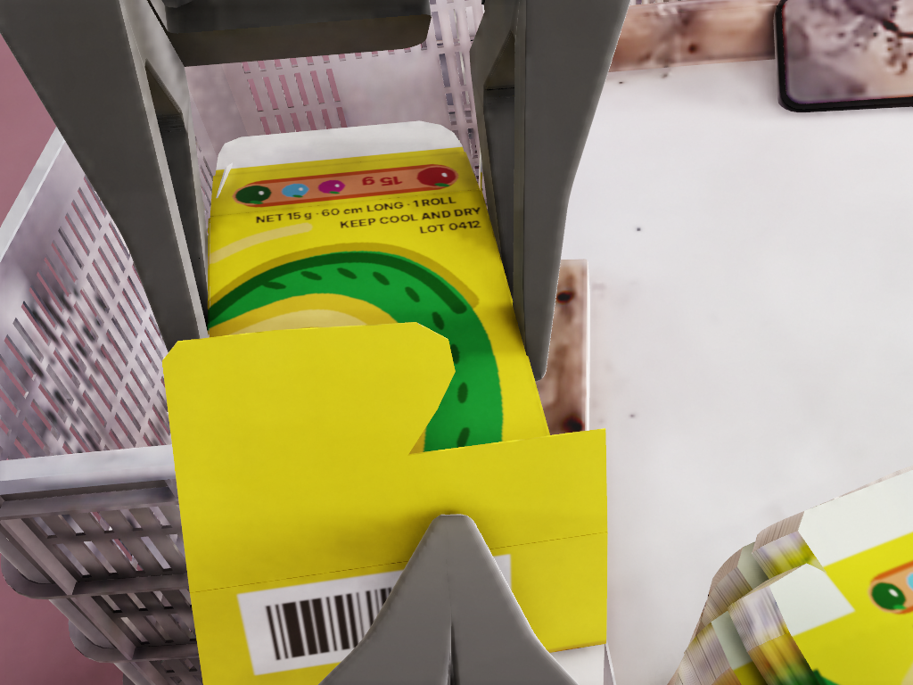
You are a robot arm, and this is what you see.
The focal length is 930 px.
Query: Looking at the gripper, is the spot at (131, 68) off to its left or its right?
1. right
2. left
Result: 2
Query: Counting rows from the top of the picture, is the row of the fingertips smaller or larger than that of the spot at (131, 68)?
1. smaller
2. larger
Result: 2
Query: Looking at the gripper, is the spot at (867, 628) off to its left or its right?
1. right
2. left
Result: 1
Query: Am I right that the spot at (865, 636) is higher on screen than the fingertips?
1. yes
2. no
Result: 2
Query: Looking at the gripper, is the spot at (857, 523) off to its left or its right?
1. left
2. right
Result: 2
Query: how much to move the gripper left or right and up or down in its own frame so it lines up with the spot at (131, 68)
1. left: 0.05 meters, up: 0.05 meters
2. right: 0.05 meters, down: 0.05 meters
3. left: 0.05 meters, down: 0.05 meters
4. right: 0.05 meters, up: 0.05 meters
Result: 1
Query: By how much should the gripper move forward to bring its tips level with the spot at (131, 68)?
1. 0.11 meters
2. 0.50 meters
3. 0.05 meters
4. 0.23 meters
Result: 3
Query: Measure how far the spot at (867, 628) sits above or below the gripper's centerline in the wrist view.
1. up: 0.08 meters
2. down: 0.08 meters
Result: 2
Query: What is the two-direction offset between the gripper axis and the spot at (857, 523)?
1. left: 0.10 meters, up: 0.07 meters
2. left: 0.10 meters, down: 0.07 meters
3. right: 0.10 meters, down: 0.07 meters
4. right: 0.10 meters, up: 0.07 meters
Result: 3
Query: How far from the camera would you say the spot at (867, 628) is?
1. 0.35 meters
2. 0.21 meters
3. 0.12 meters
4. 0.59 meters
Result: 2
